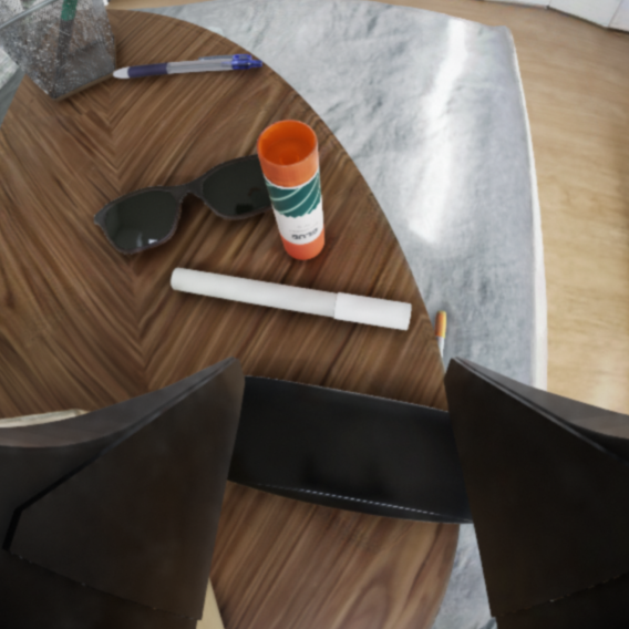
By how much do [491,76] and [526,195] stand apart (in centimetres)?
35.2

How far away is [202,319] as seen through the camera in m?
0.27

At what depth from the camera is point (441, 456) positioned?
211 mm

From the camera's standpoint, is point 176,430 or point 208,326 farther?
point 208,326

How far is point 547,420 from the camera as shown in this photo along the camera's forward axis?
0.06 meters

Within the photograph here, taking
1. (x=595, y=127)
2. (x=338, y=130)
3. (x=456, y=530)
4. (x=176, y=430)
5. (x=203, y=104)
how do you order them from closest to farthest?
(x=176, y=430) → (x=456, y=530) → (x=203, y=104) → (x=338, y=130) → (x=595, y=127)

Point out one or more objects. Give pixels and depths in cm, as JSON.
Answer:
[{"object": "glue stick", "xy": [286, 181], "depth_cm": 18.3}, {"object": "black sunglasses", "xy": [130, 213], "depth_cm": 26.3}, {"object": "white marker", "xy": [320, 302], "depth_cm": 25.0}]

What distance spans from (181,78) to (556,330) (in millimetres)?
1263

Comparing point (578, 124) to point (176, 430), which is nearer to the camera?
point (176, 430)

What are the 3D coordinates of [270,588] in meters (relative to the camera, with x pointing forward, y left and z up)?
(0.221, 0.027, -0.161)

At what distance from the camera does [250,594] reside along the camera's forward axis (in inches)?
8.69

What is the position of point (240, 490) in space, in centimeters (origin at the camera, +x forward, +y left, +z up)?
(23.8, 4.3, -10.2)

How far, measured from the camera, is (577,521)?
5.0cm

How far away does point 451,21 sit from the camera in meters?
1.03

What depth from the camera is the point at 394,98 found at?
0.90 metres

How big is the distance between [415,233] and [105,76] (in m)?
0.61

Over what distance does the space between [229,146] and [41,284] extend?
175 mm

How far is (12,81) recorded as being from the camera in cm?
101.7
